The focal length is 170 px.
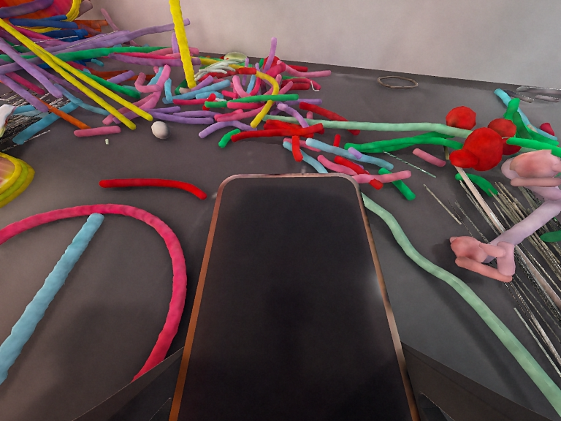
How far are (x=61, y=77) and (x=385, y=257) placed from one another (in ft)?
1.551

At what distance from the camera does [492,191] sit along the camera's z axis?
6.04 inches

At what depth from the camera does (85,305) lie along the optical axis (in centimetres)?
11.5

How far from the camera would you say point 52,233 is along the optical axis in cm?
13.8

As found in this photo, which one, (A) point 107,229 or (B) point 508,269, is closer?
(B) point 508,269

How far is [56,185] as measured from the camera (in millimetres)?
161

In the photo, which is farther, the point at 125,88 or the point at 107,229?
the point at 125,88

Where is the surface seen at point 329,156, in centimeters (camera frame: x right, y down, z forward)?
(5.0, -5.6, 18.1)

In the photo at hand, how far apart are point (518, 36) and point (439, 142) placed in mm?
192

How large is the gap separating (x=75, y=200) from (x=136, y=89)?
154mm

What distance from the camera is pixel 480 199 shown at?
0.144 m

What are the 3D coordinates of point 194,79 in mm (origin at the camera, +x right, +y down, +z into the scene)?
(-106, -163, 216)

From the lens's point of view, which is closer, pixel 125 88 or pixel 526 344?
pixel 526 344

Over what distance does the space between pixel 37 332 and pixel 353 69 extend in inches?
16.69

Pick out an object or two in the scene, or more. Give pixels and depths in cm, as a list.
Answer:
- long light green pipe cleaner (550, 389): 8.6 cm

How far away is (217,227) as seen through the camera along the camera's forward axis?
0.283 feet

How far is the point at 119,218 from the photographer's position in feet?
0.475

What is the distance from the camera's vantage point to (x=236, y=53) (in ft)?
0.860
